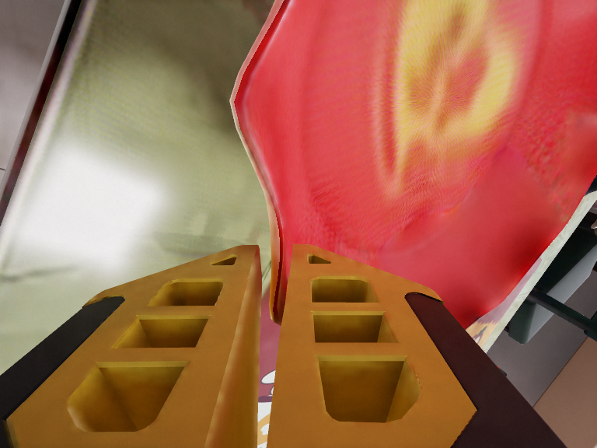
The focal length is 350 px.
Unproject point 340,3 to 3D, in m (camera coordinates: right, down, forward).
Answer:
(0.011, -0.059, 0.094)

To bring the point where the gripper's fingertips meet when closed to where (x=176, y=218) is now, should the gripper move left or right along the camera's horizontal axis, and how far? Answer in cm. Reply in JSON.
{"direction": "left", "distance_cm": 5.0}

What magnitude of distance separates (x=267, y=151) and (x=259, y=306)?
3.7 centimetres

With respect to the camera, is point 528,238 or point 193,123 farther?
point 528,238

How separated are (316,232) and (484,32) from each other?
9.8cm

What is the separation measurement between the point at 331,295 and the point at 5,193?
0.12 m

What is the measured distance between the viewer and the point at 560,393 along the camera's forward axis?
1499 mm

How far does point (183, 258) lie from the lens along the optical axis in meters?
0.17

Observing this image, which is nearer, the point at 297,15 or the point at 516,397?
the point at 516,397

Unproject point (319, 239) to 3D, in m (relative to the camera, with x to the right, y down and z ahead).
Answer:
(0.007, 0.005, 0.121)

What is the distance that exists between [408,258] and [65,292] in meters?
0.15

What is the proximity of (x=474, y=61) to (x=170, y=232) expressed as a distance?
0.14m

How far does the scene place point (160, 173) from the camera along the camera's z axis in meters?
0.15

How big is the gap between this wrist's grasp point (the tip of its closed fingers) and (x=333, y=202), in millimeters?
43

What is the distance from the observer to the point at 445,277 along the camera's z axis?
171 mm

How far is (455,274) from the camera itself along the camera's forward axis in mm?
173

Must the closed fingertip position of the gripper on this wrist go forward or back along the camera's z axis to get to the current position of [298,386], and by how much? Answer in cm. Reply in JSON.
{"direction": "back", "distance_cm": 5.1}

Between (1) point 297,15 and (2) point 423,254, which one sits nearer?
(1) point 297,15

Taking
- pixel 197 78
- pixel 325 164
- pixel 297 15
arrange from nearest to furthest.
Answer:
pixel 297 15
pixel 325 164
pixel 197 78

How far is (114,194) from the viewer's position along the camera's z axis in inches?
5.51

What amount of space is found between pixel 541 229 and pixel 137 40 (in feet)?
0.65

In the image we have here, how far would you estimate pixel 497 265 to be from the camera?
0.18 meters

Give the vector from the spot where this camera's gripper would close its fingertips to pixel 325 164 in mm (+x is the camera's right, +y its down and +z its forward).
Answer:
(14, -28, 26)

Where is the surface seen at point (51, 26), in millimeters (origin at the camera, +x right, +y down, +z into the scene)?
(-329, -264, 472)

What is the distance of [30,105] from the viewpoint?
4.66 inches

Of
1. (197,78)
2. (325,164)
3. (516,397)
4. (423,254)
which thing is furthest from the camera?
(423,254)

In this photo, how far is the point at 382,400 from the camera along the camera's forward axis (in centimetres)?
4.9
